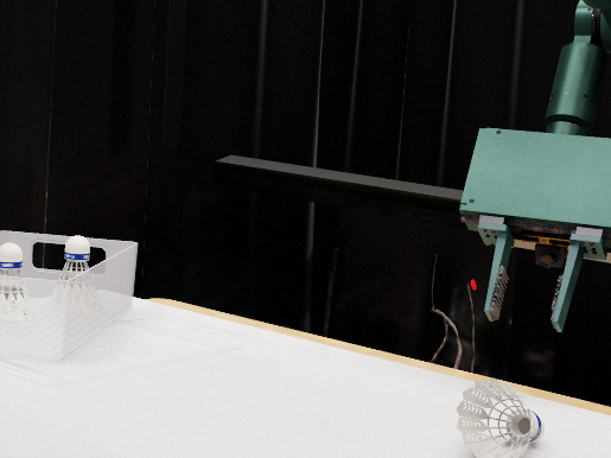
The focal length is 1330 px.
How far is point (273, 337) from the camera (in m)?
1.35
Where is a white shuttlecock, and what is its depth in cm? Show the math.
Location: (522, 432)
Edges: (464, 390), (523, 451)
Size in pixels = √((523 - 464)² + (451 - 390)²) = 85 px
Actual size ≈ 6.1 cm
Depth = focal length · actual size / size in pixels = 1330 · 6.1 / 85 = 95.4 cm
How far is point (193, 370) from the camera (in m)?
1.20
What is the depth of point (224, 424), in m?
1.04
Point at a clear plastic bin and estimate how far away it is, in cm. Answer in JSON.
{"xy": [70, 307], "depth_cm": 120.9}
